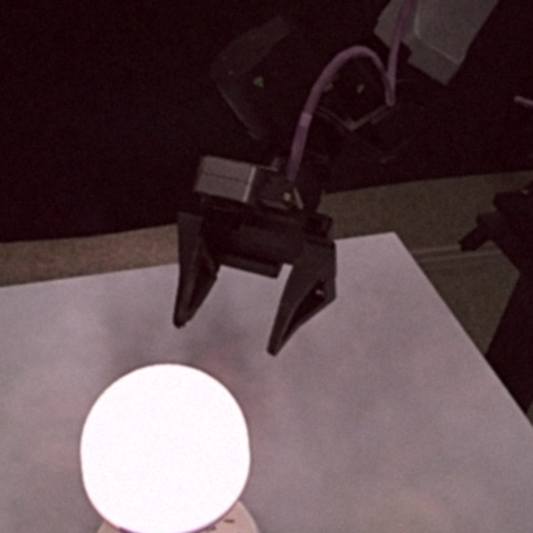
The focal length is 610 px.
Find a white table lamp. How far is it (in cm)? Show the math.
Position in the image: (167, 467)
Edge pixels: (89, 499), (241, 492)
Apparent size = sqrt((241 - 89)^2 + (499 - 492)^2) = 152 px
True size ≈ 7.6 cm
Depth = focal length * true size / apparent size = 610 * 7.6 / 152 = 30.5 cm
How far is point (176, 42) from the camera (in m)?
1.45
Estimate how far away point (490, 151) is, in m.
1.97
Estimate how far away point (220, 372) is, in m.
0.56
